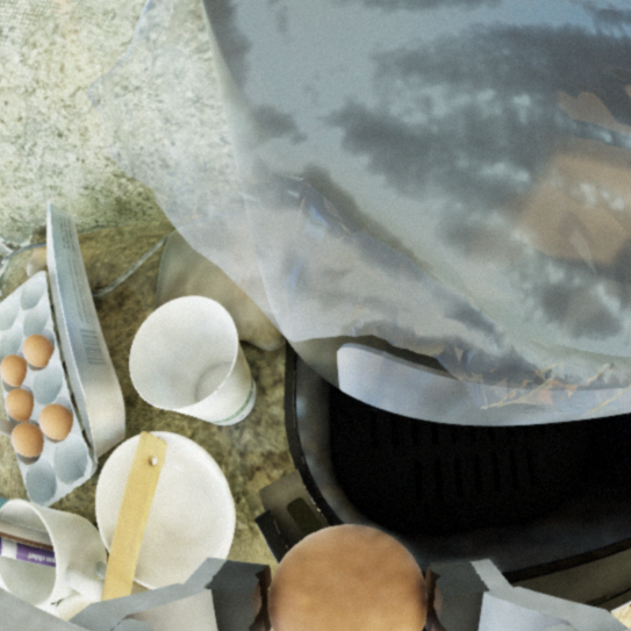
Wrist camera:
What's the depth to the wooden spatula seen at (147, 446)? 10.4 inches
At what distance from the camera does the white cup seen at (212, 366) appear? 14.1 inches
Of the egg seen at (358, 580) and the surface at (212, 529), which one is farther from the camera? the surface at (212, 529)
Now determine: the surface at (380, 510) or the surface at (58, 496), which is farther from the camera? the surface at (58, 496)
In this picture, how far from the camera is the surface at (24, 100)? 11.0 inches
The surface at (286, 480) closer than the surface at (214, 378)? yes
